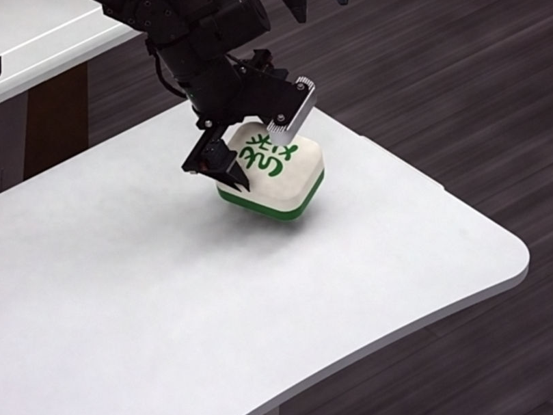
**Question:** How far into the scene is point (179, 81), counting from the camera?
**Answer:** About 2.69 meters.

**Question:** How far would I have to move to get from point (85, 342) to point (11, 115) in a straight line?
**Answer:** About 0.54 meters.

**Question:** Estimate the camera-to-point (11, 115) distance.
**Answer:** About 3.10 meters.

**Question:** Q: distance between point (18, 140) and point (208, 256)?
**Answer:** About 0.46 meters.

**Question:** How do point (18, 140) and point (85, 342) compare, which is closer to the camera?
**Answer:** Point (85, 342).

